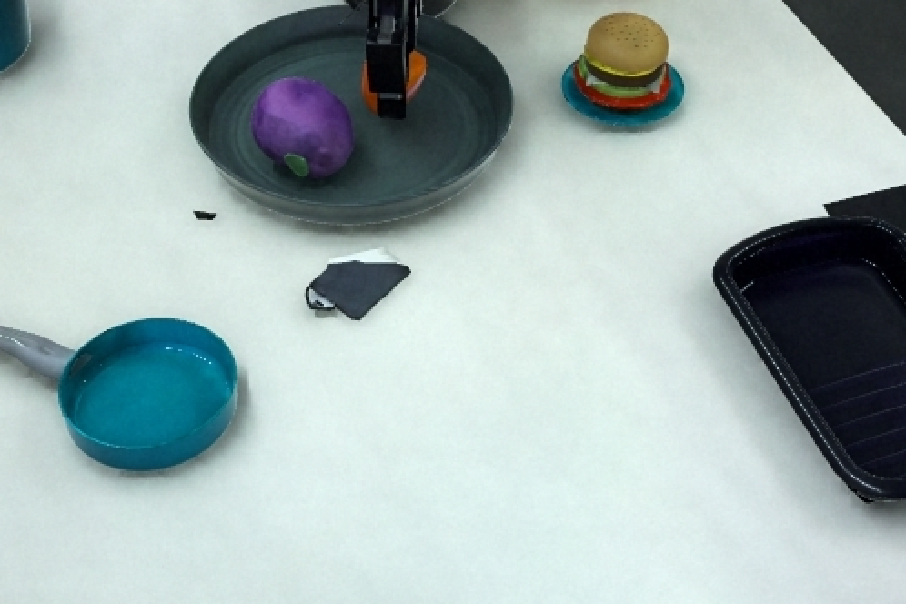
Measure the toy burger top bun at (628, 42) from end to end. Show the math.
True span ≈ 6.6 cm
Opposite edges: (585, 42), (669, 42)
Span in the image = 669 − 585 = 84 px
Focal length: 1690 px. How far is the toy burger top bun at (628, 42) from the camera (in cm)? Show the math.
Depth = focal length × true span ÷ span in the image = 1690 × 6.6 ÷ 84 = 132.8 cm
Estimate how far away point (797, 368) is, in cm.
113.8
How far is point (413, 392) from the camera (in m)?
1.116
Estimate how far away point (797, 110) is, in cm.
136.2
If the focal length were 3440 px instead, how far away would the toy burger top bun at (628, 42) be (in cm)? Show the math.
Depth = focal length × true span ÷ span in the image = 3440 × 6.6 ÷ 84 = 270.3 cm
